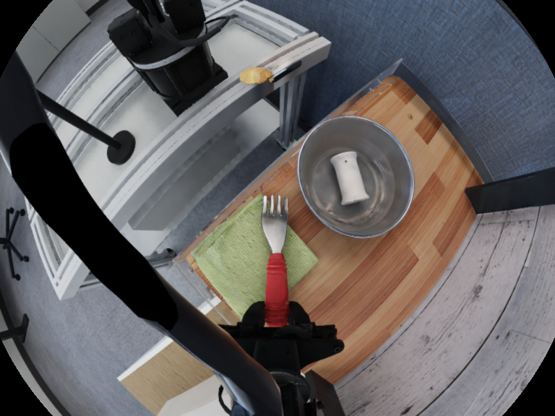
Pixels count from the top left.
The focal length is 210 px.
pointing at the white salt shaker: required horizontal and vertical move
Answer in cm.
Right 7.0 cm, up 12.9 cm.
